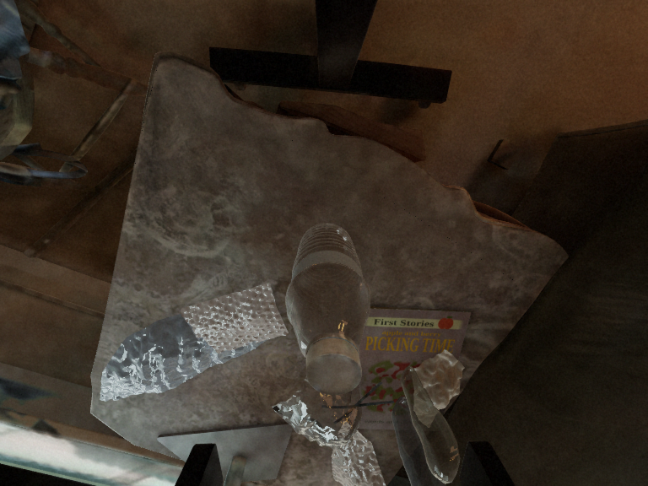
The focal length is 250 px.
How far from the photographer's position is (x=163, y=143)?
0.28 m

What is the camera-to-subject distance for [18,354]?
24.95 inches

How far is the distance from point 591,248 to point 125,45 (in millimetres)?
1160

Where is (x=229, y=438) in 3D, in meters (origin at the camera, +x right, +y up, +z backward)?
(-0.158, -0.329, -0.419)

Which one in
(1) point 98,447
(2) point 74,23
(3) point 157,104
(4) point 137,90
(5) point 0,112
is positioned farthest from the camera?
(2) point 74,23

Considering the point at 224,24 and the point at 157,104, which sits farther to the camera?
the point at 224,24

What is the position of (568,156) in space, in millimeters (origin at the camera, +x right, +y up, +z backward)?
(614, 217, -625)

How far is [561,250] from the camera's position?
31.8cm

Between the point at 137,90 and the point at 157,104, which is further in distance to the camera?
the point at 137,90

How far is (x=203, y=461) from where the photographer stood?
0.08 meters

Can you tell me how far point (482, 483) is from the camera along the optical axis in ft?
0.25

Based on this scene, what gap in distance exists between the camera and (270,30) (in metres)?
0.72

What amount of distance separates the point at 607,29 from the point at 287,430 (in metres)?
1.31

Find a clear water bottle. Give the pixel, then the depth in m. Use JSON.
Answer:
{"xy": [325, 286], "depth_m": 0.162}

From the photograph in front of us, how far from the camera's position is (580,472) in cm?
26.3

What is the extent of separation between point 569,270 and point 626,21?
961 mm

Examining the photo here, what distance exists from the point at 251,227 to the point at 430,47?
31.70 inches

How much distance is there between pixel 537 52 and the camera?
0.73 m
